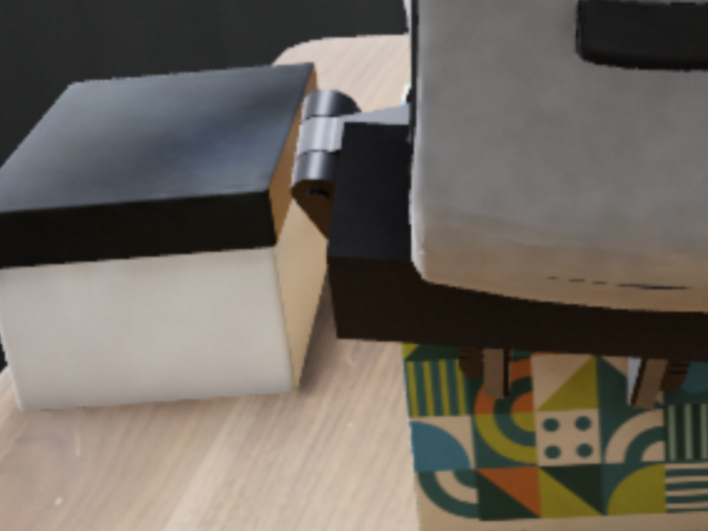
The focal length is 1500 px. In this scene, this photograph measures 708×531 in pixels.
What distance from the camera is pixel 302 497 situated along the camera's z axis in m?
0.505

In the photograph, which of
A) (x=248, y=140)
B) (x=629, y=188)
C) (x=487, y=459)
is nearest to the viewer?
(x=629, y=188)

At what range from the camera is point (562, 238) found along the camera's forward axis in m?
0.200

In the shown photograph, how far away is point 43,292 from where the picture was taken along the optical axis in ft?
1.856

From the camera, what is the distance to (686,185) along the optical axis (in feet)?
0.650

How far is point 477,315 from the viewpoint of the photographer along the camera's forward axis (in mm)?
235

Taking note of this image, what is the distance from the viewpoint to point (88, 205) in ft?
1.799

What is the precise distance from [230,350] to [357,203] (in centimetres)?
34.5

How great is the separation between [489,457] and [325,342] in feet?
0.610

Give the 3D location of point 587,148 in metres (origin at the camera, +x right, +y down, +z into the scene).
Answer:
(0.031, -0.016, 0.201)

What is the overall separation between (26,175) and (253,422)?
0.426 ft

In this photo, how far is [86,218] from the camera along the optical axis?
0.550 m

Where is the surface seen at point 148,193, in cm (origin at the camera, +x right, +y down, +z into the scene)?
(-7.4, -2.6, 55.2)

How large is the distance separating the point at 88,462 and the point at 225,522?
0.073m

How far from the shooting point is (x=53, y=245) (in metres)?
0.556

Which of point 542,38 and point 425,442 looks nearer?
point 542,38

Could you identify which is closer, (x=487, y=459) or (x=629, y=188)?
(x=629, y=188)

